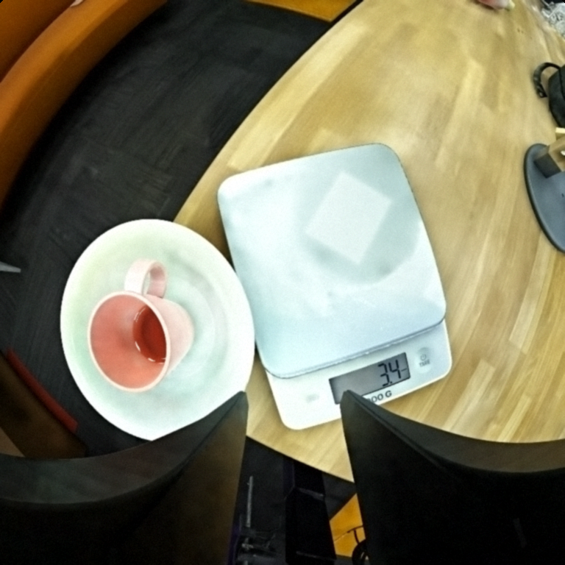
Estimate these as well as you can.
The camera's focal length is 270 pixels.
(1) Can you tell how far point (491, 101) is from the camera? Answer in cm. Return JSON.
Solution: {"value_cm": 22.2}
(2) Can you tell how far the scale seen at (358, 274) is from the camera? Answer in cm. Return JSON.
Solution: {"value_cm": 18.7}
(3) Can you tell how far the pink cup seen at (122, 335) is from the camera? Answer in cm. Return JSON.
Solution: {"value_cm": 17.7}
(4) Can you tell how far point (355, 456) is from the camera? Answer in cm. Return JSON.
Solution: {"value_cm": 7.9}
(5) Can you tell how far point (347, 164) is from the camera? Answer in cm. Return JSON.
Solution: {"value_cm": 19.0}
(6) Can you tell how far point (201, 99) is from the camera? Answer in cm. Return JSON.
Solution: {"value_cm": 97.3}
